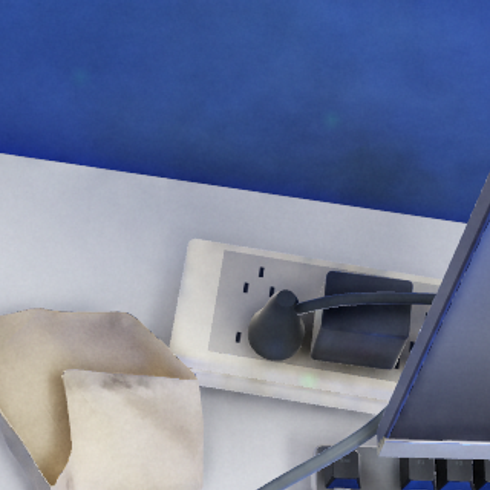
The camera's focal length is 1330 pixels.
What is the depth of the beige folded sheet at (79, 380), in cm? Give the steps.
Real size ≈ 9.2 cm
Edges: (0, 429), (155, 335)
Size in the image = √((155 − 0)² + (429 − 335)²) = 181 px
Distance = focal length × real size ÷ size in the image = 1330 × 9.2 ÷ 181 = 67.6 cm
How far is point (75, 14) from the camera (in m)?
0.67
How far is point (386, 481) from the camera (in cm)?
67.1
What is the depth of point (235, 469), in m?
0.70
